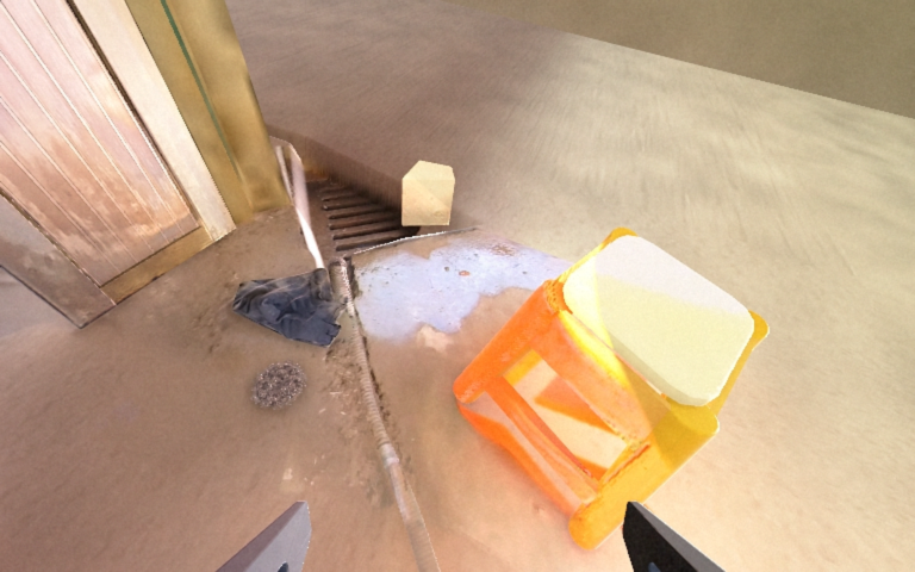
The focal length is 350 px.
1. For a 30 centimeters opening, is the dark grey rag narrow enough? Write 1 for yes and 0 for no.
1
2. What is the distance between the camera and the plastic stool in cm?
37.8 centimeters
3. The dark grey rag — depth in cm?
61.8 centimeters
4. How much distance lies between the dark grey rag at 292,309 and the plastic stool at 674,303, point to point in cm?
57.8 centimeters
